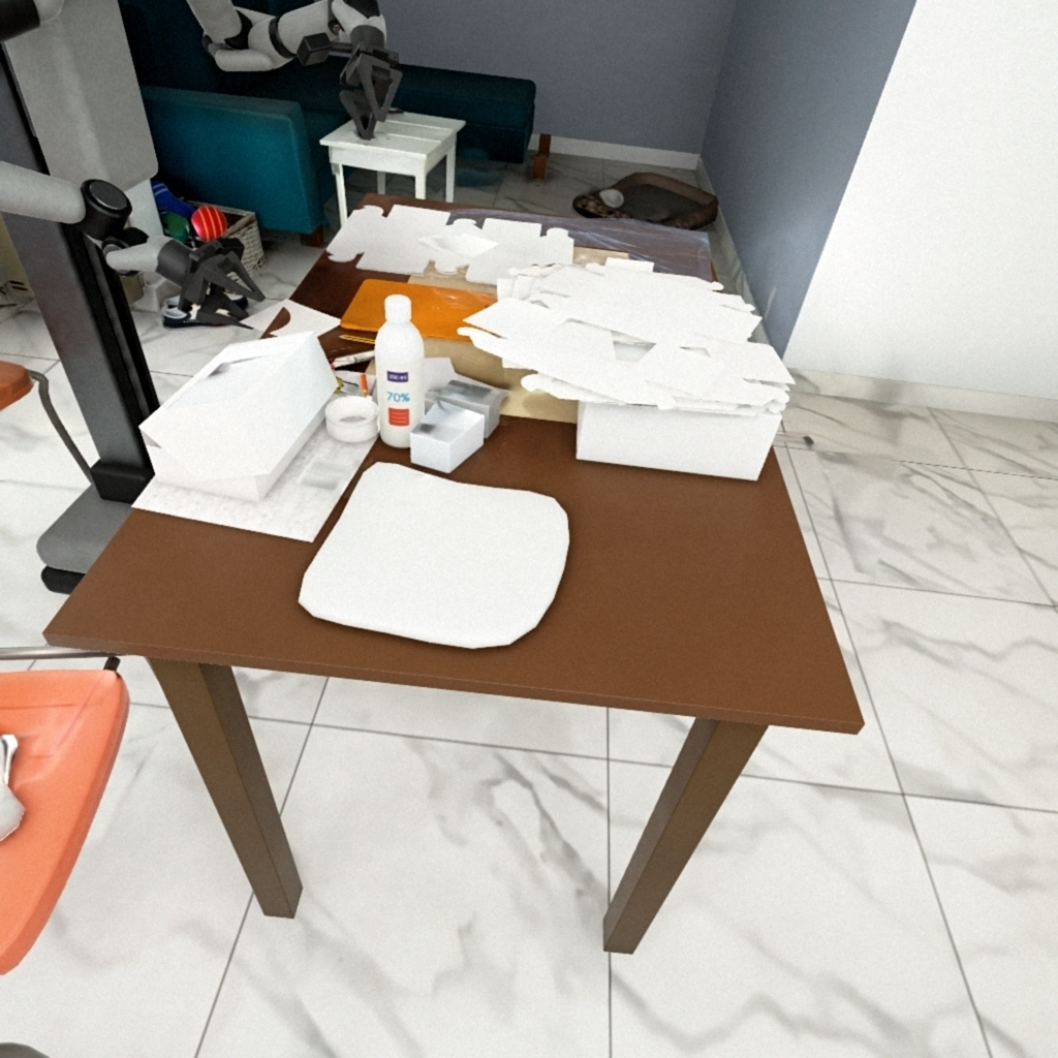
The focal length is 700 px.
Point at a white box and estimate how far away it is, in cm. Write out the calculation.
Location: (260, 403)
Edge pixels: (175, 485), (323, 352)
Size in pixels = √((323 − 175)² + (485 − 352)²) = 199 px
Physical size ≈ 21.8 cm
Depth = focal length × physical size / size in pixels = 700 × 21.8 / 199 = 76.7 cm
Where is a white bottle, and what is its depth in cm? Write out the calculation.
Location: (407, 405)
Edge pixels: (377, 385), (424, 383)
Size in pixels = √((424 − 377)² + (385 − 383)²) = 47 px
Physical size ≈ 5.3 cm
Depth = focal length × physical size / size in pixels = 700 × 5.3 / 47 = 78.9 cm
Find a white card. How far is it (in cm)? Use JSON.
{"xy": [306, 316], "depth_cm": 106.2}
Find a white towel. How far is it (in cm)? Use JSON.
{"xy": [289, 495], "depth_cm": 75.7}
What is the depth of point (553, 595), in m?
0.681
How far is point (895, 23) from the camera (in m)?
1.926
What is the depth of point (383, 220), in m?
1.369
